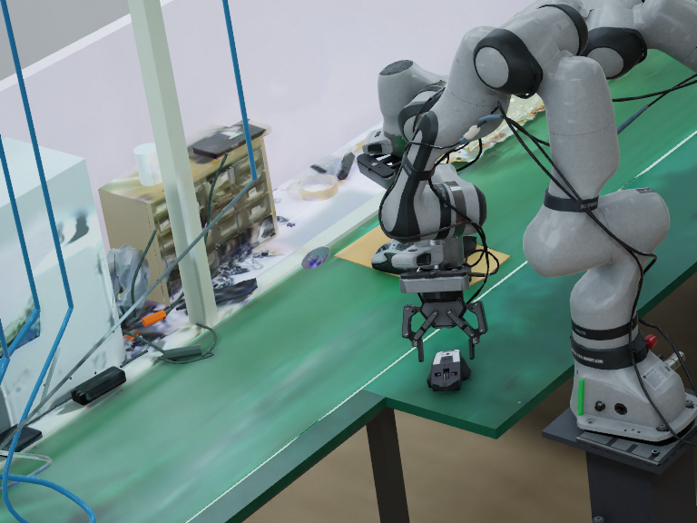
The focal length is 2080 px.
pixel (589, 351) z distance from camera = 3.50 meters
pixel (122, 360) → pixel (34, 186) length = 0.44 meters
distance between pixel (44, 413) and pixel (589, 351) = 1.02 meters
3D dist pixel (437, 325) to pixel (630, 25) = 0.64 meters
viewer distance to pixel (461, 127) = 3.49 meters
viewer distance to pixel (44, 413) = 3.82 meters
